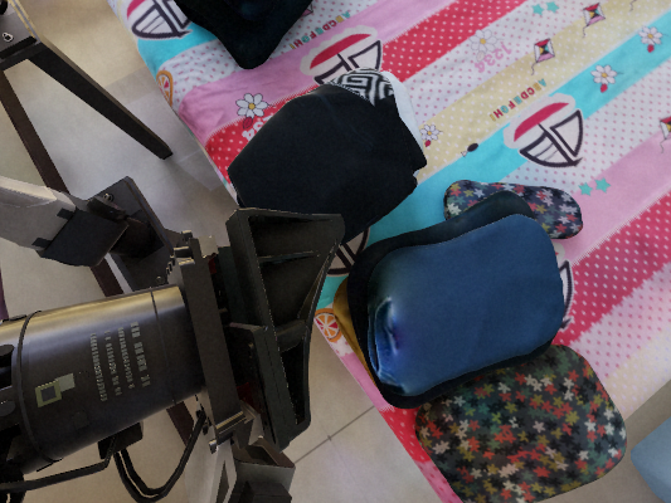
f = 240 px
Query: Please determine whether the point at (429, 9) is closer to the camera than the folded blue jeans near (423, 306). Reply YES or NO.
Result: NO
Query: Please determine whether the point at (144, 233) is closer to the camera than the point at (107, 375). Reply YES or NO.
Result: NO
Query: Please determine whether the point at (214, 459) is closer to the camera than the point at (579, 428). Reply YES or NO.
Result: YES
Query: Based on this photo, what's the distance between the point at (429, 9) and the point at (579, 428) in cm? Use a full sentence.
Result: The straight-line distance between the point at (429, 9) and the point at (579, 428) is 84.9 cm.
